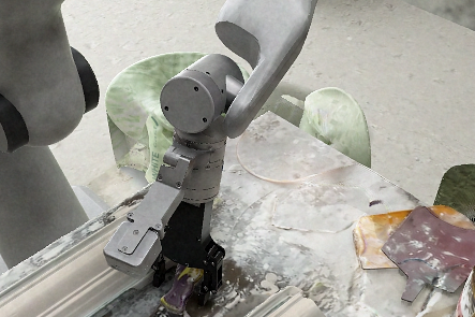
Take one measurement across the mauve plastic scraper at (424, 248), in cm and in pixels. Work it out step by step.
Real size: about 10.8 cm
Edges: (399, 225), (463, 282)
Size in pixels = sqrt((463 - 399)^2 + (282 - 225)^2) = 86 px
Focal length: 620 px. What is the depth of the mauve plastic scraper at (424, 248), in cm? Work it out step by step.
Distance from the camera = focal length * real size / size in pixels = 620 * 10.8 / 86 = 77.9 cm
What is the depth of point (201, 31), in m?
2.59
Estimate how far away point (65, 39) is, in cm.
81.0
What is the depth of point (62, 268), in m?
0.76
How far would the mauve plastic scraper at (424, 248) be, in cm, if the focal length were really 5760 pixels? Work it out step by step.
Distance from the camera = focal length * real size / size in pixels = 5760 * 10.8 / 86 = 723.3 cm
